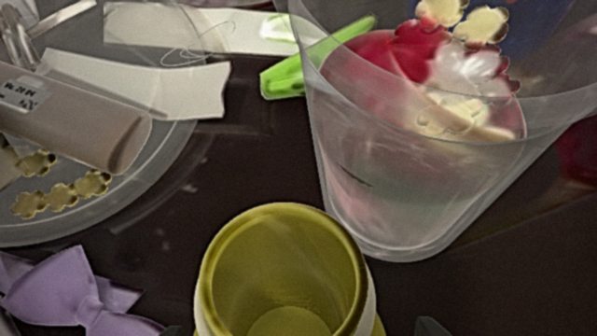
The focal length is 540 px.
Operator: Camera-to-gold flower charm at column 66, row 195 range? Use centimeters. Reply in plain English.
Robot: The gold flower charm at column 66, row 195 sits about 17 centimeters away.
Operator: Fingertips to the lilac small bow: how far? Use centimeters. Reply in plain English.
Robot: The lilac small bow is 7 centimeters away.
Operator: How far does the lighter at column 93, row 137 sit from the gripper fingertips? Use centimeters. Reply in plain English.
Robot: Something like 10 centimeters.
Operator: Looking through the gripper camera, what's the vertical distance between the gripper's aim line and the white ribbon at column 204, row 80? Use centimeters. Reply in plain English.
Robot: Estimate: 3 centimeters up.
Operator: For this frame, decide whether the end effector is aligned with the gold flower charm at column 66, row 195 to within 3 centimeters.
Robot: no
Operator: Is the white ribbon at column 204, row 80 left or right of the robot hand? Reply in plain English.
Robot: My answer: left.
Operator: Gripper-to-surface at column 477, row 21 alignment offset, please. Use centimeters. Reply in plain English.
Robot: 4 centimeters to the right and 6 centimeters up, then it's aligned.
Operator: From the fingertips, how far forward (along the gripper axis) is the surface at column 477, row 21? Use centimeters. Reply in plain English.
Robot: 5 centimeters.
